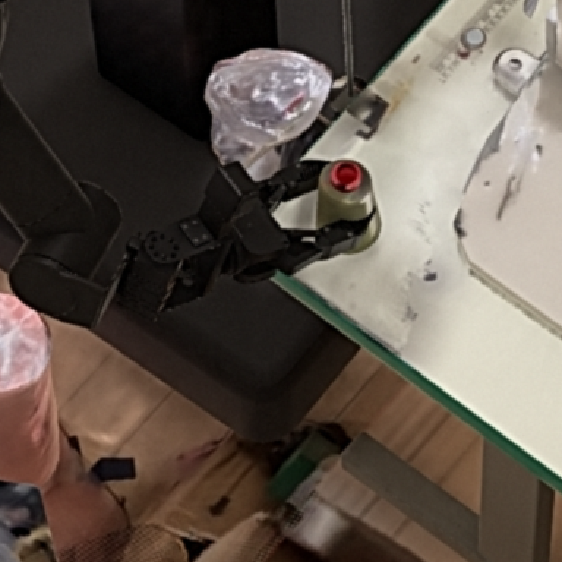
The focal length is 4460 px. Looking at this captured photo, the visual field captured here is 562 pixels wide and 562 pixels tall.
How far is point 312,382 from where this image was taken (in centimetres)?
506.2

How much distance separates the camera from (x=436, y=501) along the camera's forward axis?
5151mm

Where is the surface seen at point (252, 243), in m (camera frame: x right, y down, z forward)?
(-0.028, -0.037, 4.420)

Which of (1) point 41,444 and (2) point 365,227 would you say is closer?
(2) point 365,227

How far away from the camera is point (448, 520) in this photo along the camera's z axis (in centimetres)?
514.1

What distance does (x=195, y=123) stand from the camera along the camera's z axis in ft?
16.634

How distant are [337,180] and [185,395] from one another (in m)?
0.726

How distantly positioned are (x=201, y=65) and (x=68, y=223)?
62.1 centimetres

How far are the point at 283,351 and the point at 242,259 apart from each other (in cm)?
58.5

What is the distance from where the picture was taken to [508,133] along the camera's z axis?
460.4cm

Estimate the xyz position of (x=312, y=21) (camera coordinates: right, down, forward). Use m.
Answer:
(0.037, -0.301, 5.170)

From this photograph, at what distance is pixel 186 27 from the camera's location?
4.858 meters

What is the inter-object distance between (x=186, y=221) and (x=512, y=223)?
37.6 centimetres

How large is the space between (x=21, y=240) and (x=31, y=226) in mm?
736

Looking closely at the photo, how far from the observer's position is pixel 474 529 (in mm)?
5136

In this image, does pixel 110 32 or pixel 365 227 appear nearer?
pixel 365 227

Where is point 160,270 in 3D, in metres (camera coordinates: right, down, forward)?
(-0.118, -0.011, 4.354)

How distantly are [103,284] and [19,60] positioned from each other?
0.984ft

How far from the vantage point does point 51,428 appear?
509.2 centimetres

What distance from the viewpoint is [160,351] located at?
506.1cm
